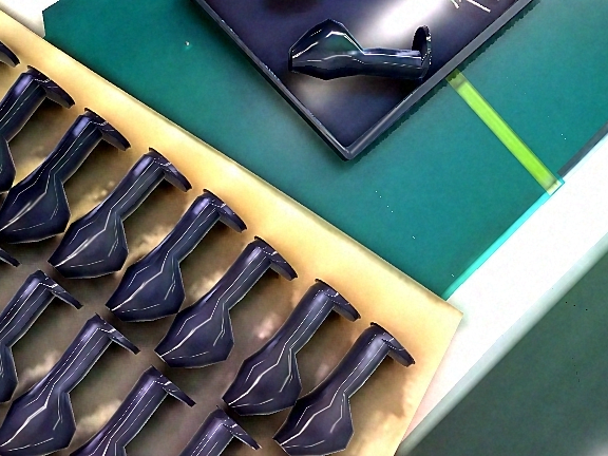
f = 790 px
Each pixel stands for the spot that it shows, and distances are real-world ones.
1. Work out how far pixel x=316, y=156 is from pixel x=16, y=417. Tell me briefly.
approx 23.5 cm
2. Let me know the depth of pixel x=98, y=419. Tell me briefly.
Pixel x=98, y=419 sits about 44.0 cm away.
3. How far does the camera sit from pixel x=193, y=284? Tell me briefly.
About 46.7 cm from the camera.
